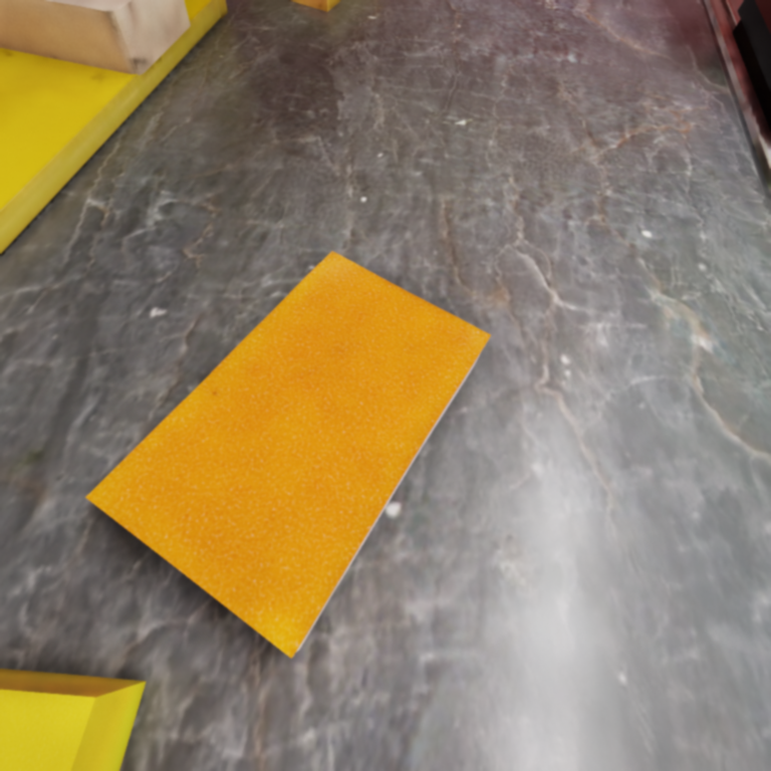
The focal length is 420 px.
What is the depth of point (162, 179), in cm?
20.9
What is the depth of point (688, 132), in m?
0.271
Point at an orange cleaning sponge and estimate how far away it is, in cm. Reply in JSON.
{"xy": [248, 517], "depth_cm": 11.5}
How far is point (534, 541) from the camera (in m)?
0.139
